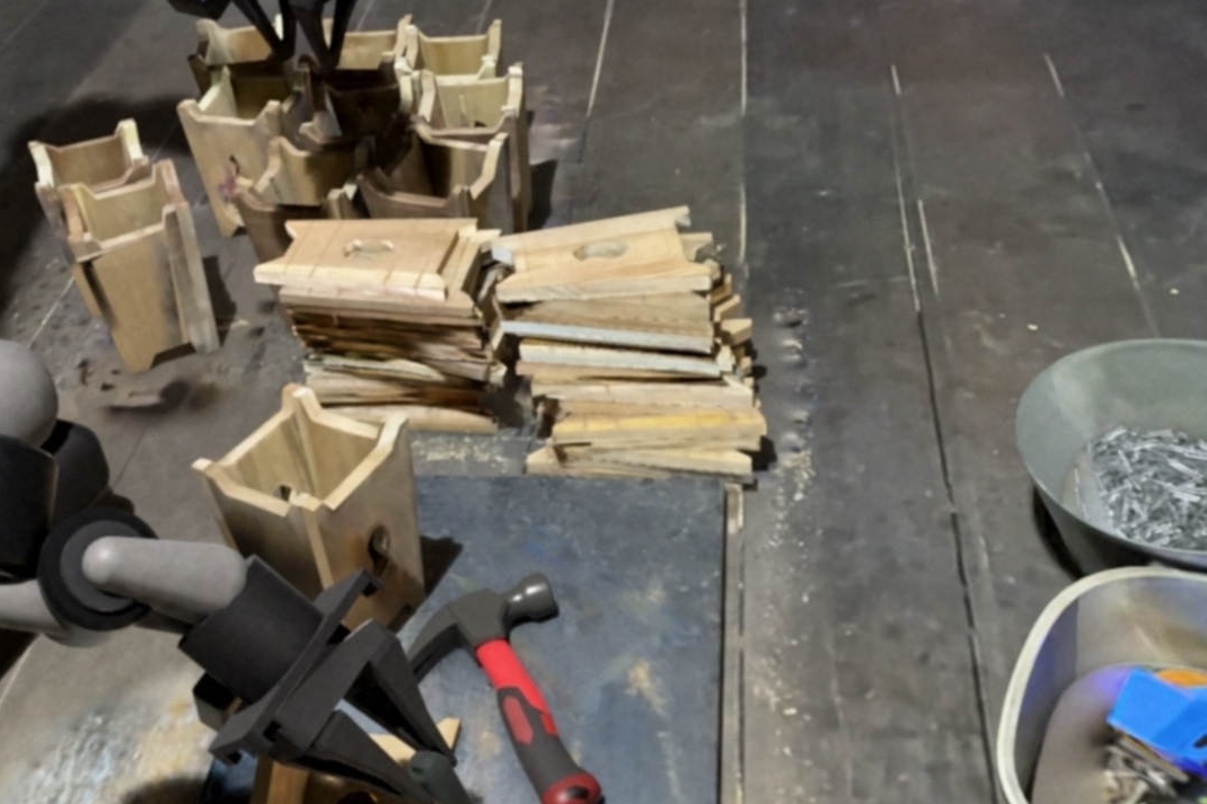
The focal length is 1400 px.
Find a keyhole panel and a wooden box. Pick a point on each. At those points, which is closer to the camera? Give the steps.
Keyhole panel: pixel (562, 256), depth ≈ 106.5 cm
Wooden box: pixel (165, 282), depth ≈ 122.3 cm
Compare the depths: 106.5 < 122.3
Answer: keyhole panel
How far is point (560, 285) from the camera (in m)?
1.03
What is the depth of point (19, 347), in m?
0.99
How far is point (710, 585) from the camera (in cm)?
96.4
